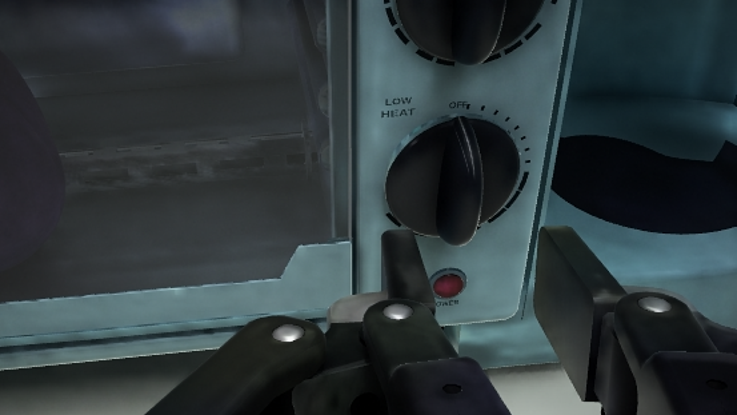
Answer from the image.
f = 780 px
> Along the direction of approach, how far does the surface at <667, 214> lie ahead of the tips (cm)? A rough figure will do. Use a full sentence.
Along the gripper's pointing direction, the surface at <667, 214> lies ahead of the fingertips by 10 cm.
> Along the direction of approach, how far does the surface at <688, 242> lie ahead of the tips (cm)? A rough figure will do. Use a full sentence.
Along the gripper's pointing direction, the surface at <688, 242> lies ahead of the fingertips by 9 cm.
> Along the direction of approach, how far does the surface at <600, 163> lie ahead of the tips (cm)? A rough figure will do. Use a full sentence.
Along the gripper's pointing direction, the surface at <600, 163> lies ahead of the fingertips by 13 cm.
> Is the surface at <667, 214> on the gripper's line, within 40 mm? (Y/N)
N
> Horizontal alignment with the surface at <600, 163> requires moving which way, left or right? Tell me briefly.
The surface at <600, 163> lies to the gripper's right.
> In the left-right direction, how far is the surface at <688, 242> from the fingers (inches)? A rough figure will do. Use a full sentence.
Taken left-right from the claw, the surface at <688, 242> is located 4 in right.
